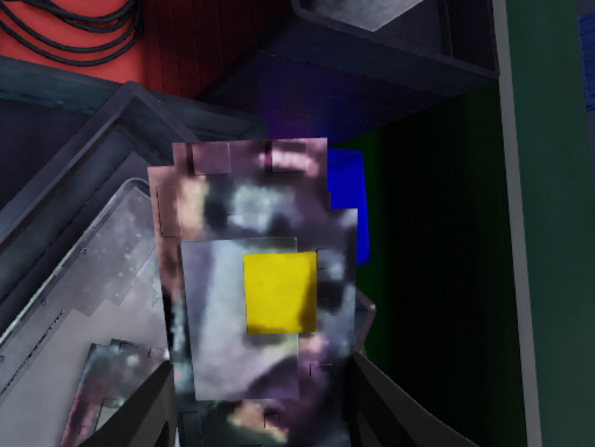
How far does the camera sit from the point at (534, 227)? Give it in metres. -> ~0.906 m
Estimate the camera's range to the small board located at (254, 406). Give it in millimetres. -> ~106 mm
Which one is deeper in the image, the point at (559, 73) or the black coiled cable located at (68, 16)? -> the point at (559, 73)
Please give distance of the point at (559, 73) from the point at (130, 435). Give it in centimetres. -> ~127.1 cm
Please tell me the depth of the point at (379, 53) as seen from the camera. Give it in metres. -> ~0.285 m
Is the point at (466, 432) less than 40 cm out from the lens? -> nope
